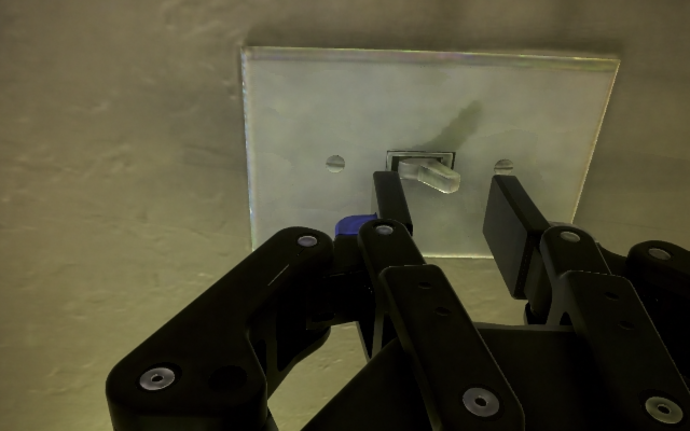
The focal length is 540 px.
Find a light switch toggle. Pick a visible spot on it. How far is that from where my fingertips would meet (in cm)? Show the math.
Where the fingertips would meet: at (440, 200), depth ~ 17.2 cm
Light switch toggle: at (438, 170), depth ~ 18.6 cm
Forward = object depth - fingertip depth = 18.6 - 17.2 = 1.4 cm
Right of the fingertips ~ 0.2 cm
Down from the fingertips ~ -1.1 cm
Straight-line distance = sqrt(forward**2 + right**2 + down**2) = sqrt(1.4**2 + 0.2**2 + (-1.1)**2) = 1.8 cm
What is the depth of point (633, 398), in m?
0.076
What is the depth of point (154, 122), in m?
0.186
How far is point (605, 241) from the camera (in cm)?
21.5
